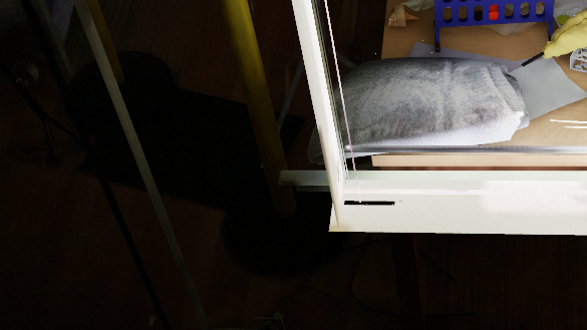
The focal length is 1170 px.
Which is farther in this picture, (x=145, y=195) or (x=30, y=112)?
(x=30, y=112)

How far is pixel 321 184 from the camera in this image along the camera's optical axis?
98.63 inches

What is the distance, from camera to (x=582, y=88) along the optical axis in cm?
252.1

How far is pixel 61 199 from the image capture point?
3.53 metres

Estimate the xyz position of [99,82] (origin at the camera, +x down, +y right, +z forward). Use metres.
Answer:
(-0.263, -0.620, 3.737)

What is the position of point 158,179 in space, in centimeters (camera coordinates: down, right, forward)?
(4.2, -40.8, 352.2)

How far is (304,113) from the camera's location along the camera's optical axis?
3.61 m

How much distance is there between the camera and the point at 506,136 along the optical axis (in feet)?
7.88

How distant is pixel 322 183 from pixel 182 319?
0.86 meters

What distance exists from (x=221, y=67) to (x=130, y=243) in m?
1.20

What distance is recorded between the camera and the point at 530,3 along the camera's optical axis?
257.4 centimetres

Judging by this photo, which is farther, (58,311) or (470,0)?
(58,311)

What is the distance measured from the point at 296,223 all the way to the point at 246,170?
0.31 m

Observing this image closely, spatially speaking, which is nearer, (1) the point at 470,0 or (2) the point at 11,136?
(1) the point at 470,0

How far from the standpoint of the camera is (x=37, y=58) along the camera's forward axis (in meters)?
3.83

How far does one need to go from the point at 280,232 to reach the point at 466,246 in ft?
1.69

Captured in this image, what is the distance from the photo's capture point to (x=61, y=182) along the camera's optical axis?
357.7 cm

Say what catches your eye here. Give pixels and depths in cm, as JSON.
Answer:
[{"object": "barrier post", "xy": [284, 231], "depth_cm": 325.6}]
